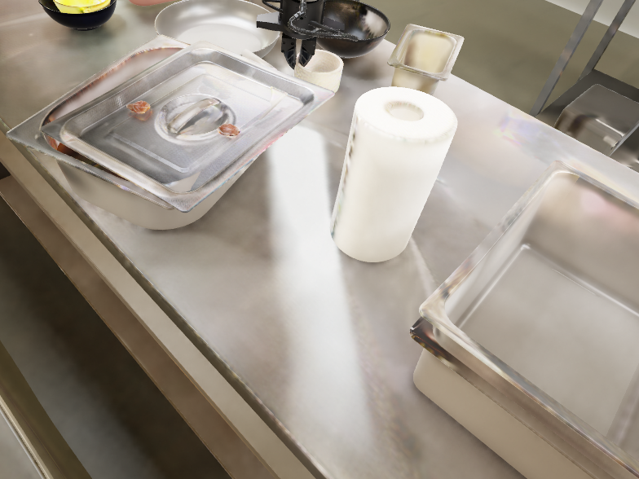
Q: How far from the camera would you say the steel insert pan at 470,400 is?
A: 18.8 inches
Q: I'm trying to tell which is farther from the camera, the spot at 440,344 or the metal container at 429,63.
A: the metal container at 429,63
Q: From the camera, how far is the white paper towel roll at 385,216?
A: 23.4 inches
